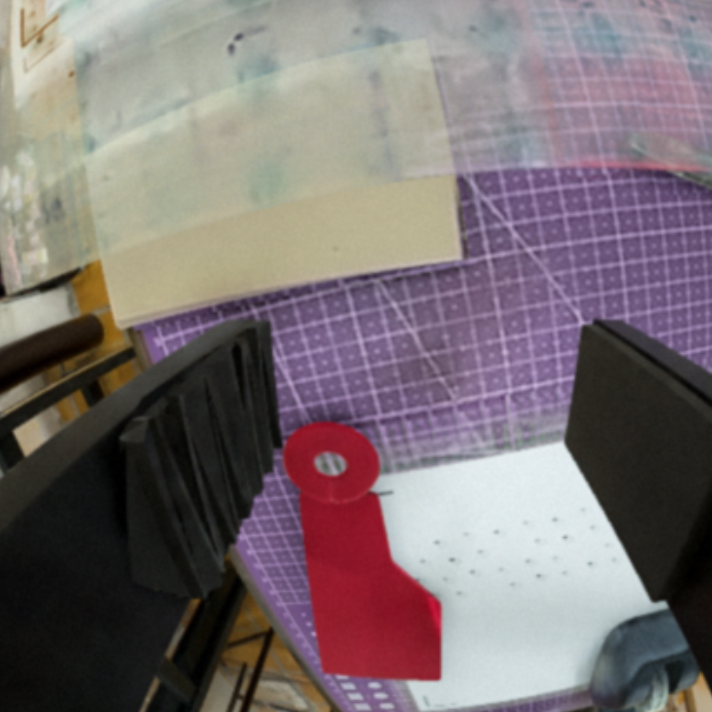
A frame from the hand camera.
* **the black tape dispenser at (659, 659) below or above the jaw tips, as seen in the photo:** below
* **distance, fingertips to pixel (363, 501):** 3.9 inches
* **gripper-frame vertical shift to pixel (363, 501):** down by 3.0 inches
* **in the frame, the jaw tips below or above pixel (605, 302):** below
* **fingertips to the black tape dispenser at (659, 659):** right by 5.5 inches, then down by 6.9 inches, then forward by 1.0 inches
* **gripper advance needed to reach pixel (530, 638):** 2.3 inches
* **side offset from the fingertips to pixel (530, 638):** right by 2.7 inches
